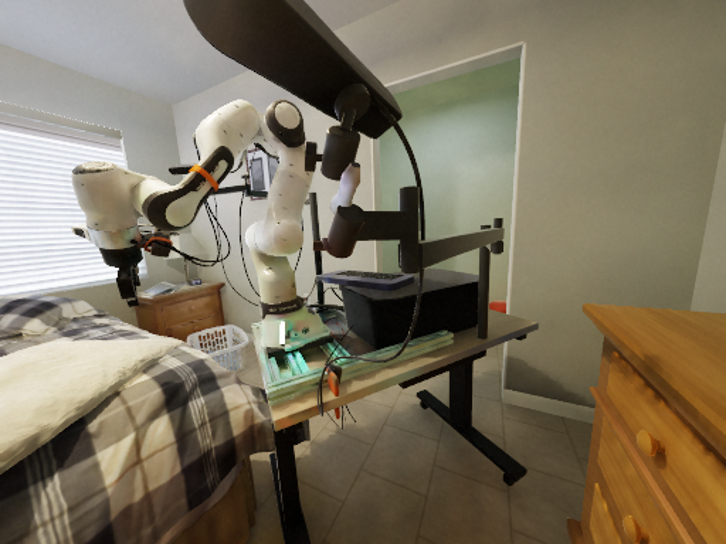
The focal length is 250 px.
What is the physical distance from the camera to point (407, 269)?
0.692ft

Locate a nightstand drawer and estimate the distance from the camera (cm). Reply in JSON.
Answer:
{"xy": [172, 320], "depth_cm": 224.4}

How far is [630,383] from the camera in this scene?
1.928ft

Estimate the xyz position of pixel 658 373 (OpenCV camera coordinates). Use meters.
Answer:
(0.510, 0.175, 0.437)

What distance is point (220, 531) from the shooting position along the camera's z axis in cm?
85.3

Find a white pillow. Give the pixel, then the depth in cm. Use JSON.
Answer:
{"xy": [53, 373], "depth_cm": 67.3}

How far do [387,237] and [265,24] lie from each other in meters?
0.14

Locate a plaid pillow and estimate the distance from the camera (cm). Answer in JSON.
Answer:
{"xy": [26, 310], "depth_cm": 121.5}

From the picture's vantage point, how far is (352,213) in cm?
19.0

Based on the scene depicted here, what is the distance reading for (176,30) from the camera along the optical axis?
5.393ft

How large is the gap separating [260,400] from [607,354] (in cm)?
112.9

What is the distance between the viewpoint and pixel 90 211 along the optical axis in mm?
535

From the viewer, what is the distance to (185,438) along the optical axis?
734mm

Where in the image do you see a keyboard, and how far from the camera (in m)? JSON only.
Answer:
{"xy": [380, 279], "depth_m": 0.902}

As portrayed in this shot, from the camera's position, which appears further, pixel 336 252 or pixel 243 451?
pixel 243 451

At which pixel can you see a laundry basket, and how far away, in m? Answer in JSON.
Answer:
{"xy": [230, 335], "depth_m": 2.441}

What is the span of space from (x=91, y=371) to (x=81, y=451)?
0.20 metres

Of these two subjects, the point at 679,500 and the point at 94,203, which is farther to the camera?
the point at 94,203

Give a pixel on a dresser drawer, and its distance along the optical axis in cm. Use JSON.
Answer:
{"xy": [702, 500], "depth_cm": 38.2}

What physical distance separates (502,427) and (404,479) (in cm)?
65.4

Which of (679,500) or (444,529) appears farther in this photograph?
(444,529)

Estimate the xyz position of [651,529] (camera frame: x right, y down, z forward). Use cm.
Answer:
(56.2, 50.1, 49.3)

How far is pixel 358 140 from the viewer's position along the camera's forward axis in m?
0.17
